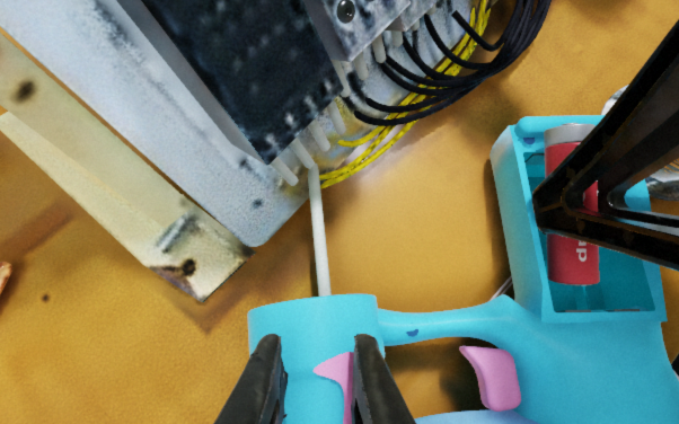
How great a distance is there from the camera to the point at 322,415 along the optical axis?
96 mm

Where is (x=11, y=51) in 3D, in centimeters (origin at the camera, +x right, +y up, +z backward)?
(-7.7, 3.8, -8.8)

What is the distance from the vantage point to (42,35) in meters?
0.080

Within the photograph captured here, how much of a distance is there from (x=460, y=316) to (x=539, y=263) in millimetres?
31

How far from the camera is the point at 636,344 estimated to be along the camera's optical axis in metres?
0.110

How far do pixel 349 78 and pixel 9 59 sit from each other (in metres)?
0.094

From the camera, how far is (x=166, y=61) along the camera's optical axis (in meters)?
0.095

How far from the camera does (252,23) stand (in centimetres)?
8.4

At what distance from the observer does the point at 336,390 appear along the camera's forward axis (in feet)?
0.324

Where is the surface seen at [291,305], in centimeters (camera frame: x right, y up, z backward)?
(-1.3, -2.6, -10.4)

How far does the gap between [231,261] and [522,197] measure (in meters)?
0.107

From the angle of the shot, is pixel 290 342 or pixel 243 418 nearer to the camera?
pixel 243 418

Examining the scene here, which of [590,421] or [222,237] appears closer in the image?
[590,421]

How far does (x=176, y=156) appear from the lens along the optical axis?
0.107 meters

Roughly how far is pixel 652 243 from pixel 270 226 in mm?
111

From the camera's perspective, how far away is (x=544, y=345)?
0.363 feet

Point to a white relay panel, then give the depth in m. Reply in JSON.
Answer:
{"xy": [217, 133], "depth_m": 0.112}

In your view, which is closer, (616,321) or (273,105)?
(273,105)
